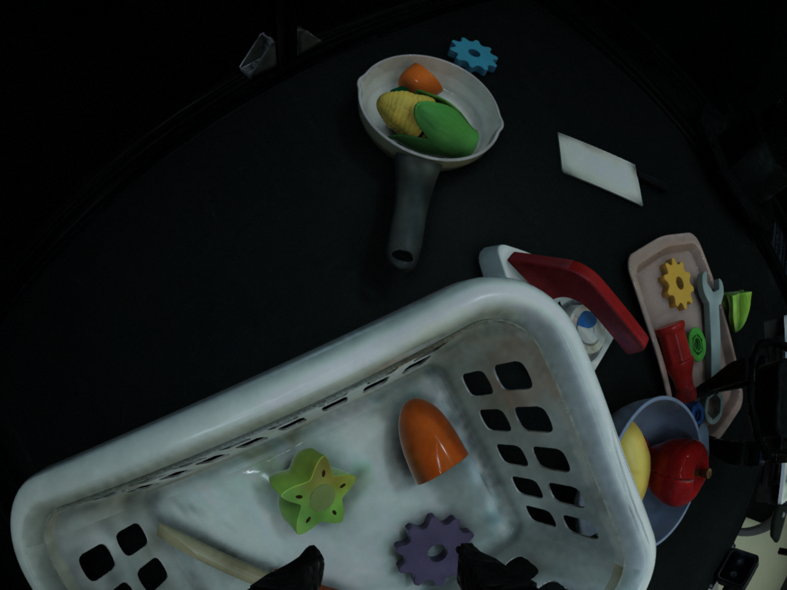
Tell me: the light gray wrench @ 712,358 or the orange toy @ 418,440, which is nearer the camera? The orange toy
the orange toy @ 418,440, width ~0.03m
Determine the distance from the light gray wrench @ 712,358 to the orange toy @ 418,440. ~0.33m
How far from the camera would you say the green toy @ 322,499 is? ~0.18m
